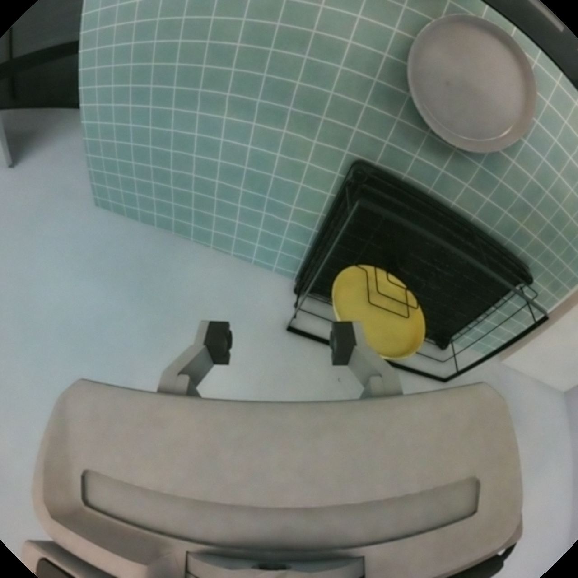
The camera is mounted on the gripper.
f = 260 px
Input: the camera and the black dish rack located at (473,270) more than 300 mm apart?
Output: Yes
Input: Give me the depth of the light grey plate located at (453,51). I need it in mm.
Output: Around 180 mm
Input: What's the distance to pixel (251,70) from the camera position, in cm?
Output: Around 27.9 cm
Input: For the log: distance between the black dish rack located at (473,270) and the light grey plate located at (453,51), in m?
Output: Around 0.382 m
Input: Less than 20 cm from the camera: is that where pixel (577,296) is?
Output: No
